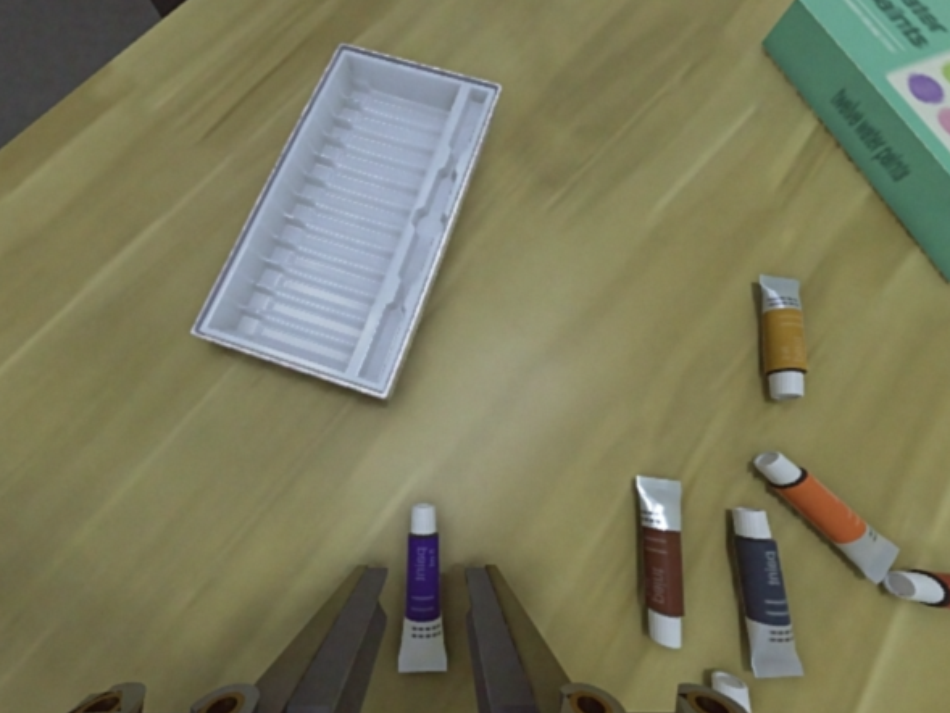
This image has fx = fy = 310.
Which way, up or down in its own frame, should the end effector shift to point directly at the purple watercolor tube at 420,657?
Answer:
Go down.
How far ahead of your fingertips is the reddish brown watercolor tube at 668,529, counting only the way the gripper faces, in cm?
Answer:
1.3 centimeters or so.
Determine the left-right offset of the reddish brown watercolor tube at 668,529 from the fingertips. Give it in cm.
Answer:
Roughly 10.0 centimeters to the right.
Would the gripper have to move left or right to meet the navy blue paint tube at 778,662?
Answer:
The answer is right.
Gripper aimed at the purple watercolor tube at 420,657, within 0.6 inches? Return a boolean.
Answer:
false
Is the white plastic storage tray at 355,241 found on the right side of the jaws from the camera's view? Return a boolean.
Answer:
false
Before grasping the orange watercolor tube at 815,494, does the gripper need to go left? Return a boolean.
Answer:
false
